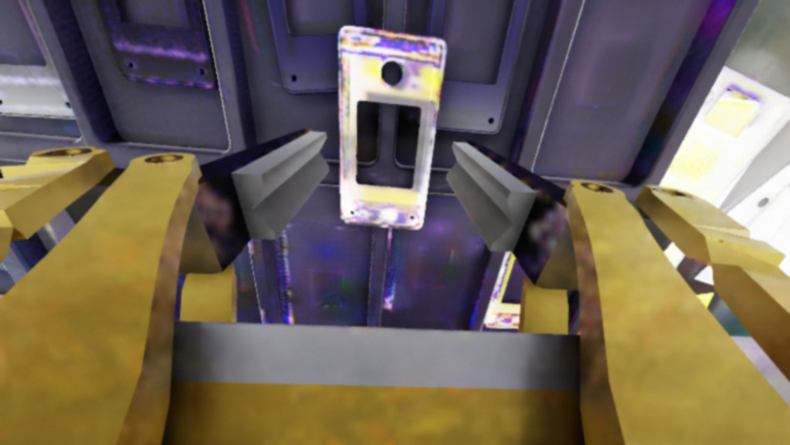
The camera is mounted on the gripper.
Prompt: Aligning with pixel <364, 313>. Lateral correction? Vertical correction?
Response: Slide 24 mm left and 143 mm down.

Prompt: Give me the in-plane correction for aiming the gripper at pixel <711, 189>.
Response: Translate 343 mm right and 61 mm down.

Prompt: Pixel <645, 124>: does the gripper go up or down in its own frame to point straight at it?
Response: It's up in the gripper's frame.

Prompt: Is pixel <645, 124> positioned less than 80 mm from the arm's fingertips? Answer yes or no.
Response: No.

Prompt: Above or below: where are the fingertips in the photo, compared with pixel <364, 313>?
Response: In the photo, the fingertips are above pixel <364, 313>.

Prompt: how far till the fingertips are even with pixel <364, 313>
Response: Pixel <364, 313>: 6 mm.

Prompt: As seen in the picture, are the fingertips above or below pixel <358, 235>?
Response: In the picture, the fingertips are above pixel <358, 235>.

